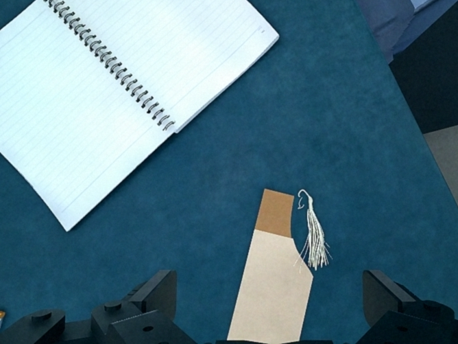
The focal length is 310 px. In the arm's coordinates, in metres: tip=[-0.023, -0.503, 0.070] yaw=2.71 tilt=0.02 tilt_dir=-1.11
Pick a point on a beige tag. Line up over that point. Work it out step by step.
Beige tag: pixel (271, 248)
Going straight down, the gripper lands at: (268, 227)
Error right in the image ≈ 0.003 m
Error up in the image ≈ -0.021 m
Image right, in the arm's axes = (cos(yaw), sin(yaw)) = (cos(2.71), sin(2.71)) = (-0.908, 0.418)
Image up, in the arm's axes = (-sin(yaw), cos(yaw)) = (-0.418, -0.908)
Move = error right * image right + error up * image up = 0.003 * (-0.908, 0.418) + (-0.021) * (-0.418, -0.908) = (0.006, 0.020) m
Goal = tip + move = (-0.023, -0.503) + (0.006, 0.020) = (-0.017, -0.483) m
Length of the move = sqrt(0.006^2 + 0.020^2) = 0.021 m
Lined up before moving (within 0.02 m)? 0.021 >= 0.02, so no
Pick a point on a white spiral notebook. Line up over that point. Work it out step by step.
White spiral notebook: pixel (105, 58)
Going straight down, the gripper lands at: (268, 227)
Error right in the image ≈ -0.172 m
Error up in the image ≈ 0.174 m
Image right, in the arm's axes = (cos(yaw), sin(yaw)) = (cos(2.71), sin(2.71)) = (-0.908, 0.418)
Image up, in the arm's axes = (-sin(yaw), cos(yaw)) = (-0.418, -0.908)
Move = error right * image right + error up * image up = -0.172 * (-0.908, 0.418) + 0.174 * (-0.418, -0.908) = (0.083, -0.230) m
Goal = tip + move = (-0.023, -0.503) + (0.083, -0.230) = (0.060, -0.733) m
Length of the move = sqrt(0.083^2 + (-0.230)^2) = 0.245 m
Lined up before moving (within 0.02 m)? 0.245 >= 0.02, so no
